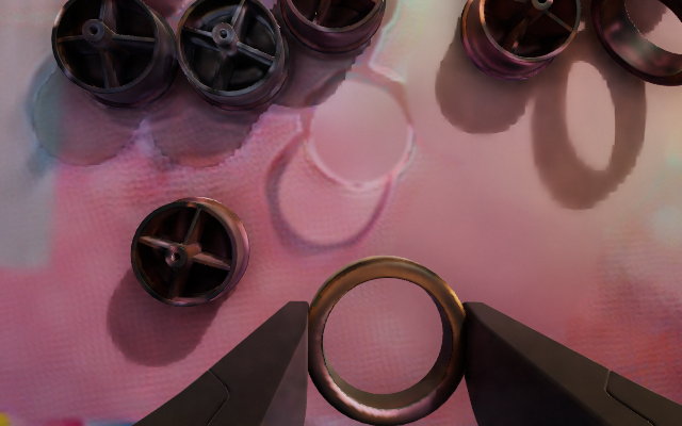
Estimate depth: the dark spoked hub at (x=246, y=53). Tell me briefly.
Looks like 5.1 inches.
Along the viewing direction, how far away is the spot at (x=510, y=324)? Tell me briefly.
Its depth is about 3.7 inches.
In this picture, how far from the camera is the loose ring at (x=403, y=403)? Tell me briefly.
4.1 inches.
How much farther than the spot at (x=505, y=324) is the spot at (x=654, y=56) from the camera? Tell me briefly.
Close to 1.8 inches.
